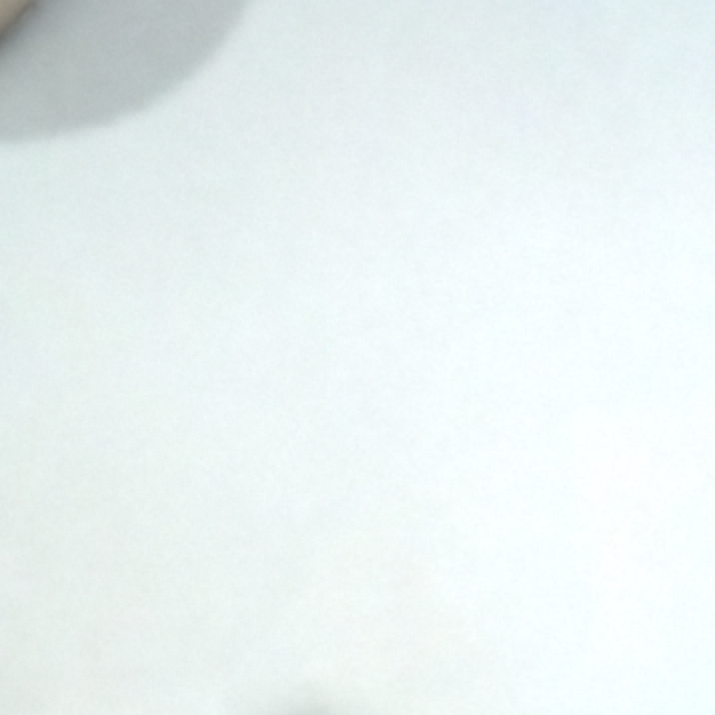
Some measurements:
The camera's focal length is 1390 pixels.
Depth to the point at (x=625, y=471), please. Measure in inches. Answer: Approximately 8.1 inches
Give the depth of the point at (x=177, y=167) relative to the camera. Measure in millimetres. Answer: Approximately 220 millimetres
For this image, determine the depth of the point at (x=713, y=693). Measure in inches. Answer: Approximately 7.7 inches
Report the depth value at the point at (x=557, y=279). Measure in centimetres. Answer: Approximately 21.8 centimetres
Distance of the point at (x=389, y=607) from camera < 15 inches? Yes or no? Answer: Yes
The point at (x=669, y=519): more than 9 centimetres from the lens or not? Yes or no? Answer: Yes
